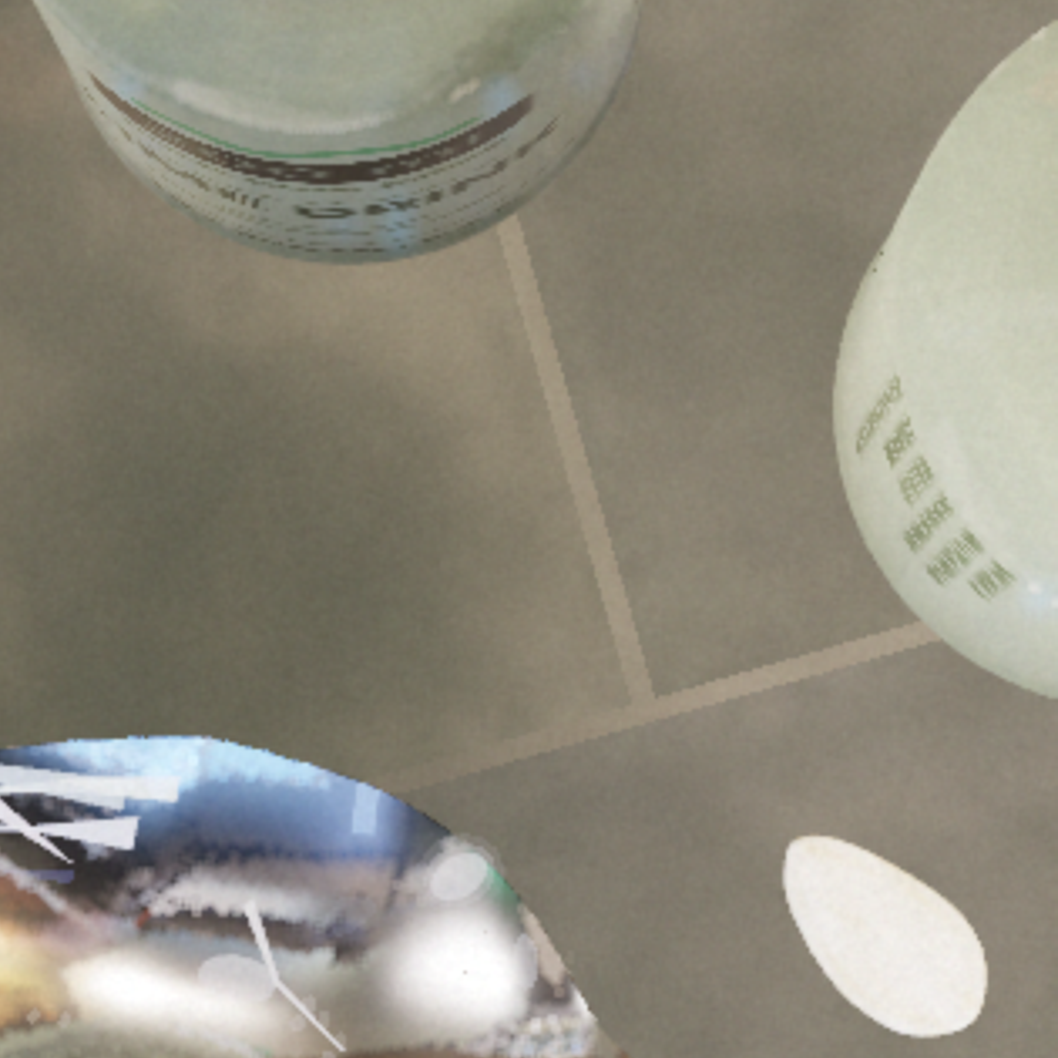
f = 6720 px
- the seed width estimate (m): 0.01
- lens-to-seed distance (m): 0.55
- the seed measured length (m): 0.02
